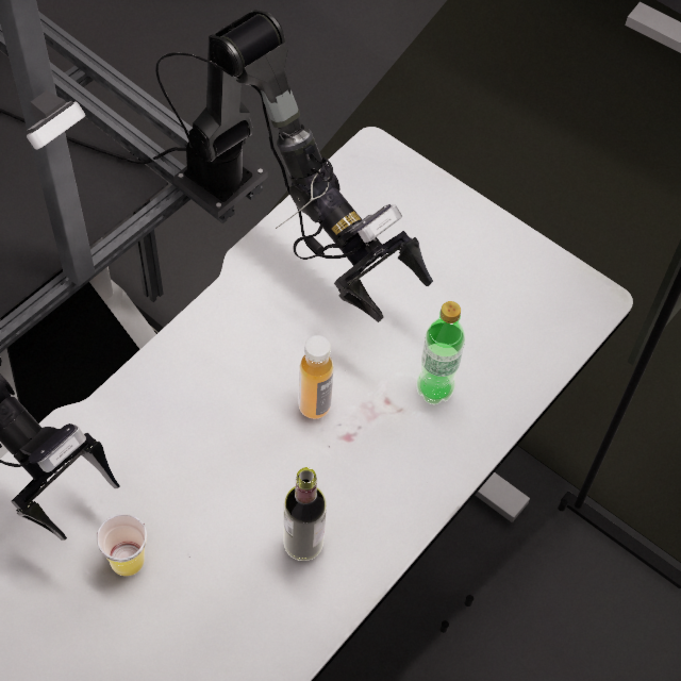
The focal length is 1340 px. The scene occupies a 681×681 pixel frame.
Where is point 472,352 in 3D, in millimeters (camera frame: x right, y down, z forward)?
(221, 20, 2242)

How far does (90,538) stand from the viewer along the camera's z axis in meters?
2.04

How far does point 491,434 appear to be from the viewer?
2163 millimetres

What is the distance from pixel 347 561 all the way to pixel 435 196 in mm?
720

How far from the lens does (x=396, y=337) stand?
7.387ft

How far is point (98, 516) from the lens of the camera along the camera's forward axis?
2060mm

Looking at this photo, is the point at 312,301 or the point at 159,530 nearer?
the point at 159,530

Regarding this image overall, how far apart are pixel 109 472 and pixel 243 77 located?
614mm

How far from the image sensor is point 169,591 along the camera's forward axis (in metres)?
2.00

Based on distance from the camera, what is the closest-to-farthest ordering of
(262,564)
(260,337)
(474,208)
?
(262,564) < (260,337) < (474,208)

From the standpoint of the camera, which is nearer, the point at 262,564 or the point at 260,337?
the point at 262,564

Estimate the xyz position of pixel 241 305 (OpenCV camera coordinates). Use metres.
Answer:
(-0.168, -0.058, 2.272)

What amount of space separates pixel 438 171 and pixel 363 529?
2.360ft

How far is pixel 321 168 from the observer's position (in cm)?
208.2

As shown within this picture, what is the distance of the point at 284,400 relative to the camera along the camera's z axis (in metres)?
2.18

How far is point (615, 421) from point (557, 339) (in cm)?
38.2

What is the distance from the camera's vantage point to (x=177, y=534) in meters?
2.05
